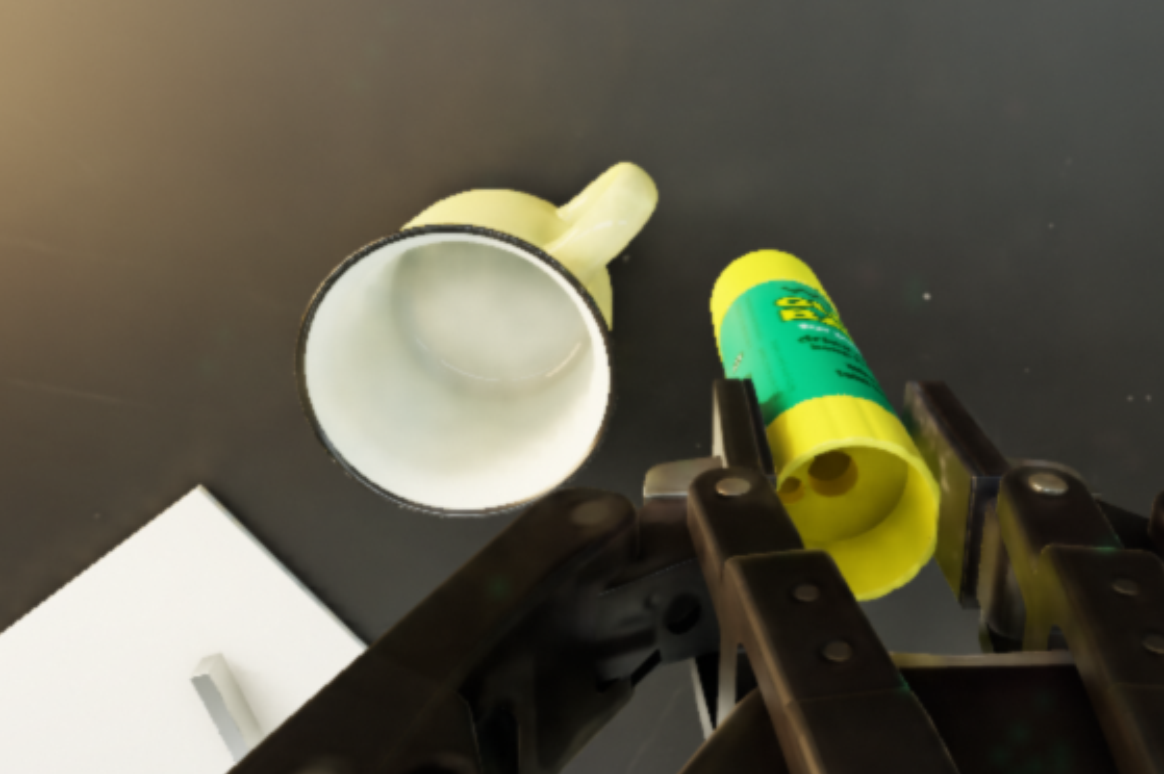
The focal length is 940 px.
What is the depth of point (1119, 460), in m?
0.40
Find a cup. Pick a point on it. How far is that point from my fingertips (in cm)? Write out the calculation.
Where the fingertips would meet: pixel (825, 432), depth ≈ 17.1 cm
Cup: pixel (498, 311), depth ≈ 36.2 cm
Forward = object depth - fingertip depth = 36.2 - 17.1 = 19.1 cm
Right of the fingertips ≈ -10.0 cm
Down from the fingertips ≈ -1.6 cm
Total distance = √(forward² + right² + down²) = √(19.1² + (-10.0)² + (-1.6)²) = 21.6 cm
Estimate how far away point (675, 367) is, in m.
0.38
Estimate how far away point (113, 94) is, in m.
0.34
